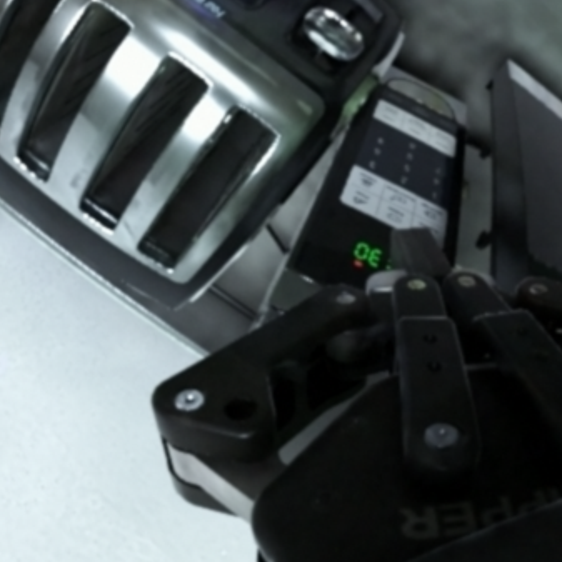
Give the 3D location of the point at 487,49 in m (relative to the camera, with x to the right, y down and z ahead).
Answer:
(0.179, -0.197, 0.376)

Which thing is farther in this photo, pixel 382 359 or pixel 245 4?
pixel 245 4

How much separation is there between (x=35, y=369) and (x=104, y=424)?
0.111 m

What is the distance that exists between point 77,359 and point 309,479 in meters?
0.615

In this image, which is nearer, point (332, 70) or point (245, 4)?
point (245, 4)

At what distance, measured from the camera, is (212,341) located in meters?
0.720

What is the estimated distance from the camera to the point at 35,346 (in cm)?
59.6

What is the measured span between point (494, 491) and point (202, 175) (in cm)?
40.0

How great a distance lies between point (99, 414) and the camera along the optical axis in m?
0.608

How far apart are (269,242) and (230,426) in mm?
568

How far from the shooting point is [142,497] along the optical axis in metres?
0.590

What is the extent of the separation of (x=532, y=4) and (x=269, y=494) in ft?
1.377

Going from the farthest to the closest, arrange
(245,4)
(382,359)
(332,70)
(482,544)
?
(332,70)
(245,4)
(382,359)
(482,544)

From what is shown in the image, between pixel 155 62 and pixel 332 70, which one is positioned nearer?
pixel 155 62

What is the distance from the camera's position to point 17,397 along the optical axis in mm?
556

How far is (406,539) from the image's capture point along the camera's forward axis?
0.207ft

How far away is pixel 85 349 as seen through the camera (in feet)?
2.080

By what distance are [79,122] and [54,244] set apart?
0.390 meters

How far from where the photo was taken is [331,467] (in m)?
0.077

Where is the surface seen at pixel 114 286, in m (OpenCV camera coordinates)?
(-0.230, 0.010, 0.671)

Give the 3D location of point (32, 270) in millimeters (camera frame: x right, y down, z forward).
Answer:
(-340, -6, 633)

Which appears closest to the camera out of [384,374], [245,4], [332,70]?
[384,374]

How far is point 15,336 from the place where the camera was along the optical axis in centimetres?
58.6
